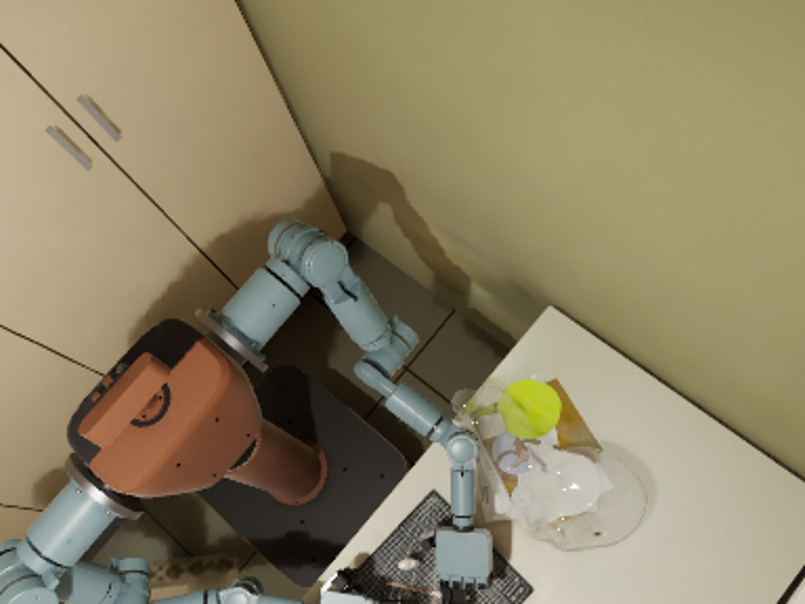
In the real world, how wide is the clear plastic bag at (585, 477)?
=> 0.25 m
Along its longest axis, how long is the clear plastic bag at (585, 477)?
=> 0.43 m
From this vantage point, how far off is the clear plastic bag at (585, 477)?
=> 1.63 m
